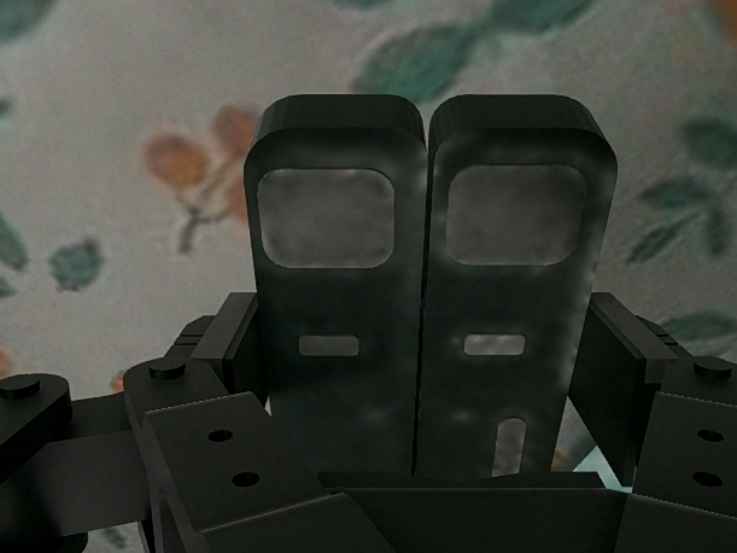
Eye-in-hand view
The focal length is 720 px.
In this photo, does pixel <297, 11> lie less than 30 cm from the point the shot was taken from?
Yes.
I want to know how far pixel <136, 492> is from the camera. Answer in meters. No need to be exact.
0.10 m.
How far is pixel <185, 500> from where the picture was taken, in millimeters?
63 mm.
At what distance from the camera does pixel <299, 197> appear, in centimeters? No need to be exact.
12 cm.
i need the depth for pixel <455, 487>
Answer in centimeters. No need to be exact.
8 cm.
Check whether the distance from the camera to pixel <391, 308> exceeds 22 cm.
No.
